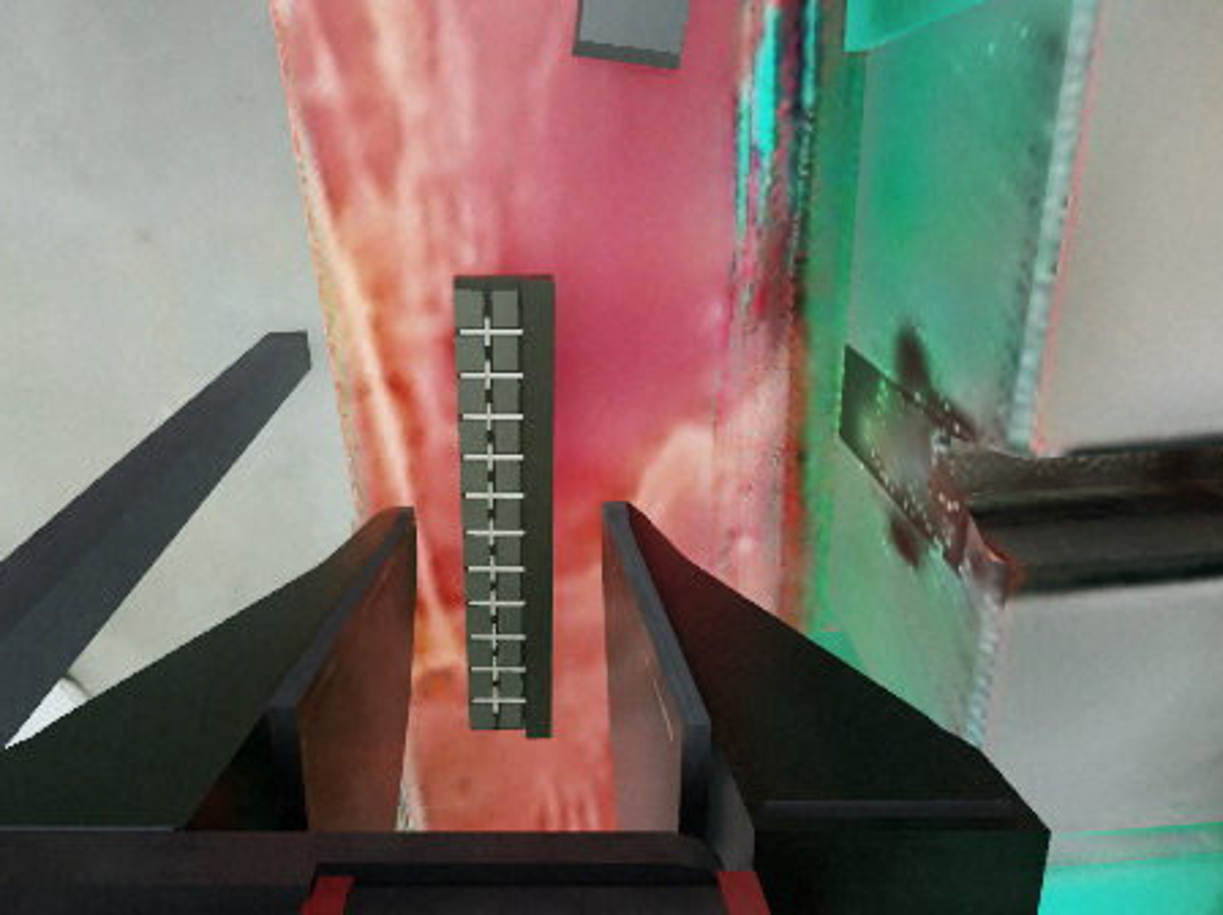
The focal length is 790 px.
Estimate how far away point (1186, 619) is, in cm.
9.5
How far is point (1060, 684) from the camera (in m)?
0.098
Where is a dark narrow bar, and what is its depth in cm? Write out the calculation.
Location: (507, 461)
Opposite edges: (461, 506), (552, 506)
Span in pixels = 552 - 461 = 91 px
Real span ≈ 1.7 cm
Depth = focal length · real span / span in pixels = 790 · 1.7 / 91 = 14.8 cm
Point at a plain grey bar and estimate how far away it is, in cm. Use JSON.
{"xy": [616, 17], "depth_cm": 11.9}
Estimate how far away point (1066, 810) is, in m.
0.105
